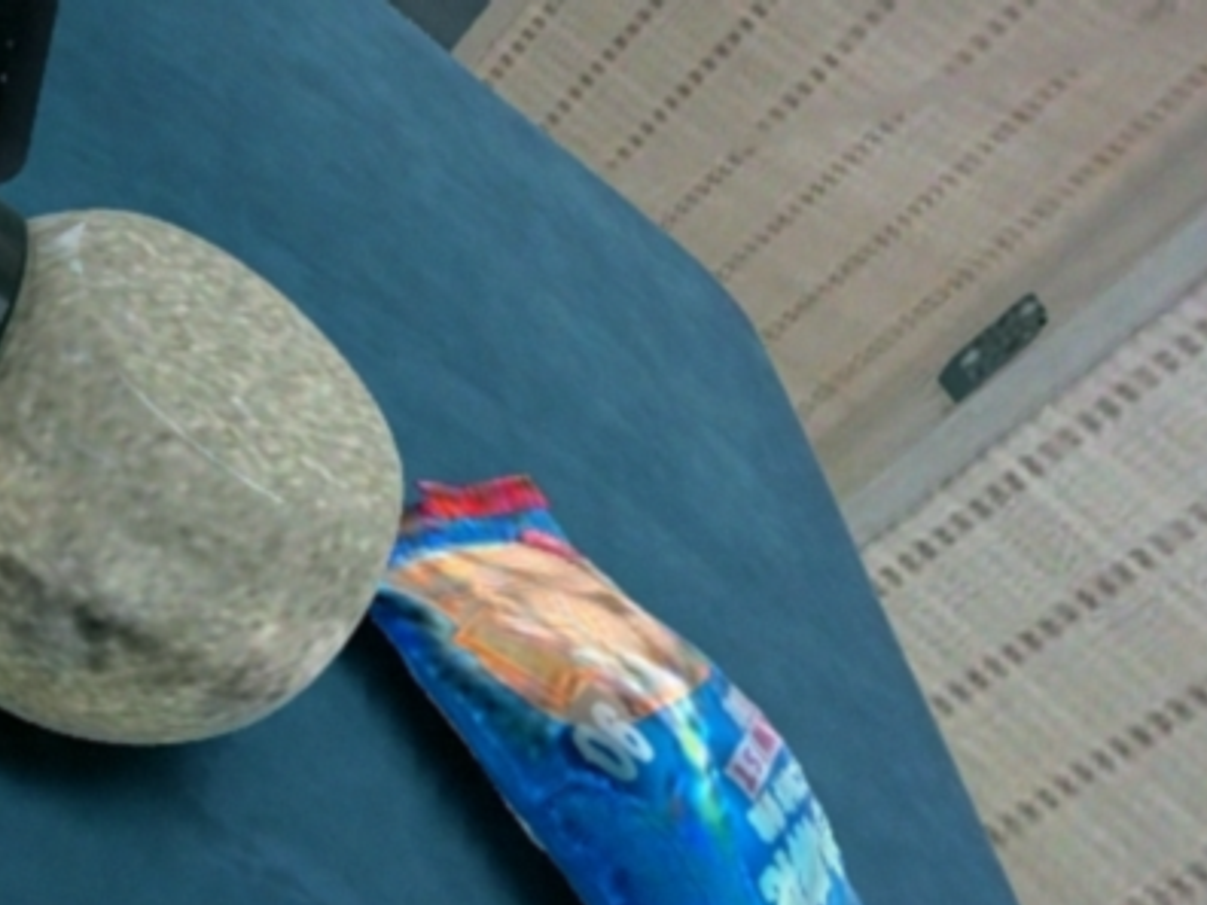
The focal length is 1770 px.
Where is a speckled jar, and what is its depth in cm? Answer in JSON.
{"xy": [74, 504], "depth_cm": 26.4}
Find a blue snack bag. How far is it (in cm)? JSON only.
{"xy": [708, 824], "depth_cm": 37.8}
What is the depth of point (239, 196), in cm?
52.5
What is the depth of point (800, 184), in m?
0.99
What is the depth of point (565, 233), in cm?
75.5
